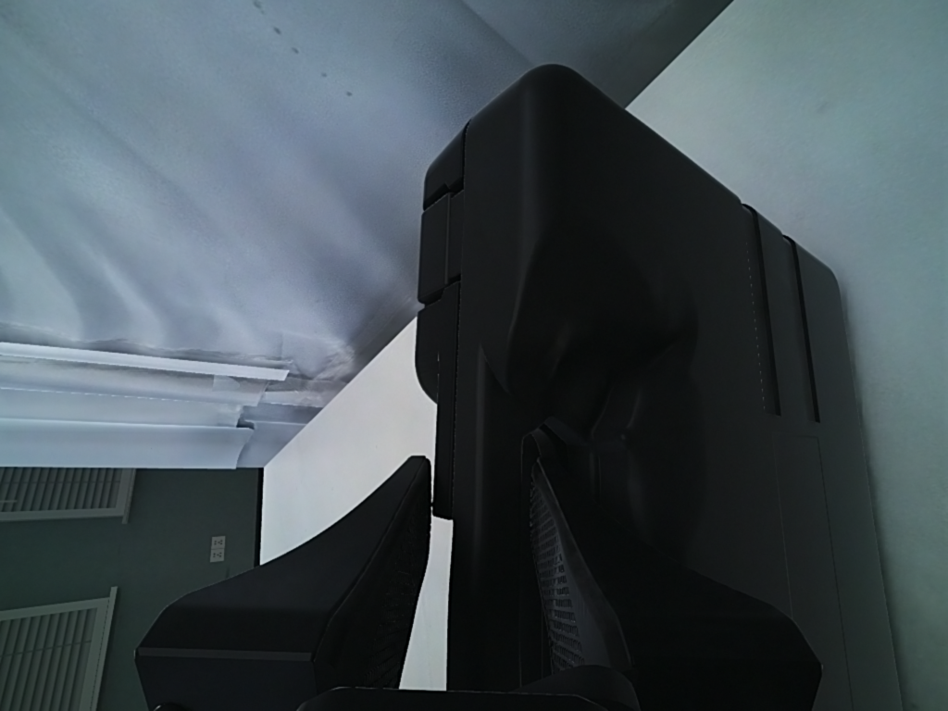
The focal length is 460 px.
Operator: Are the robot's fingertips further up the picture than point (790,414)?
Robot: no
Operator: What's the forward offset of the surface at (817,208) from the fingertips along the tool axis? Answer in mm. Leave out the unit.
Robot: 161
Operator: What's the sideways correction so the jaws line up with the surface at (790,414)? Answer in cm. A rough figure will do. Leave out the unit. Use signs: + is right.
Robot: 11
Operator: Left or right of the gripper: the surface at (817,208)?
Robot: right
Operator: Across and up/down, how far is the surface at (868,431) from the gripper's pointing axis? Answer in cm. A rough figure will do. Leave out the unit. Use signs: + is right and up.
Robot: 18, -3
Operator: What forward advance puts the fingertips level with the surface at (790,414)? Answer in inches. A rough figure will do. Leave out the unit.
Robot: 2
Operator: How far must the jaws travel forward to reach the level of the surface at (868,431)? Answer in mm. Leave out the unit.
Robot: 98
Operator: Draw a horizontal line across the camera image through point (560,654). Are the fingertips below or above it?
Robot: above
